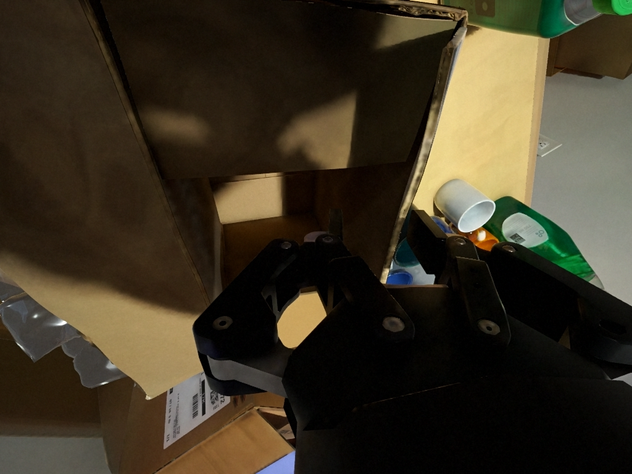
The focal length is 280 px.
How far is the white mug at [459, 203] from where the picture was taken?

51.9 cm

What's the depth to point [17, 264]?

14.8 cm

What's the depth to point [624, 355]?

7.7 cm

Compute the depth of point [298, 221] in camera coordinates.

48.1 cm

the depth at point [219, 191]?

42.3 cm

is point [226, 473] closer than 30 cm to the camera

no

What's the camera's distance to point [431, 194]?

57.2 cm

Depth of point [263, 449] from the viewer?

36.3 cm

